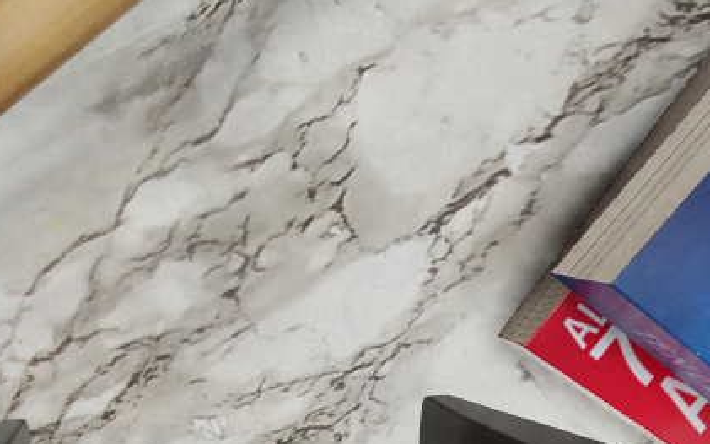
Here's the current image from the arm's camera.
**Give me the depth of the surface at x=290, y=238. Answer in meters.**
0.196 m.

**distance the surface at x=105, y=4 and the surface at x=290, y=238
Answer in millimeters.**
109 mm.

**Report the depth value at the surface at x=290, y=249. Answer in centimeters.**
19.6 cm.

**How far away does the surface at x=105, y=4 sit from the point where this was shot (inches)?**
3.8 in.

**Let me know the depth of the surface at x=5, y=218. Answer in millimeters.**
172 mm.

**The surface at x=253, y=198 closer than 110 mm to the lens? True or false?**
False.

